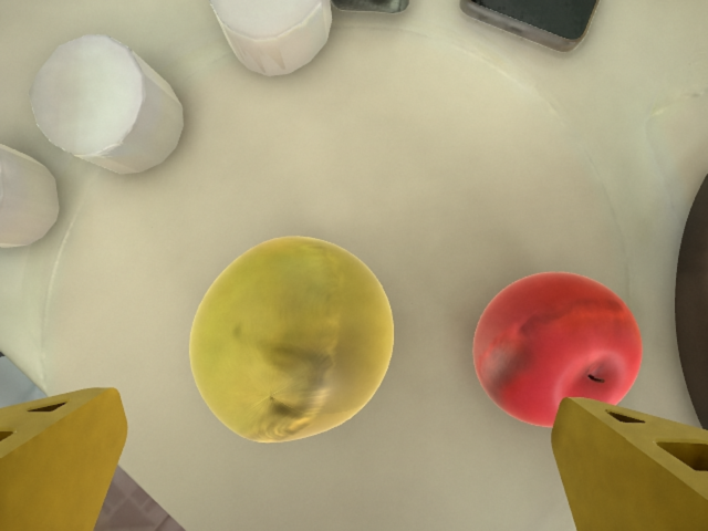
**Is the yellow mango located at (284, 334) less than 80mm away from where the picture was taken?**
nope

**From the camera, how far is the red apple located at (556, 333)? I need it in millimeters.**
Approximately 170mm.

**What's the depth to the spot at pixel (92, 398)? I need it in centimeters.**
It's roughly 8.0cm from the lens.

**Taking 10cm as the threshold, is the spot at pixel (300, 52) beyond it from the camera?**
yep

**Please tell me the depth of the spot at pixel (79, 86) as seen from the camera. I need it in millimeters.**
Somewhere near 215mm.

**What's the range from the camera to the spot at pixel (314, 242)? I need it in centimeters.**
17.8cm.

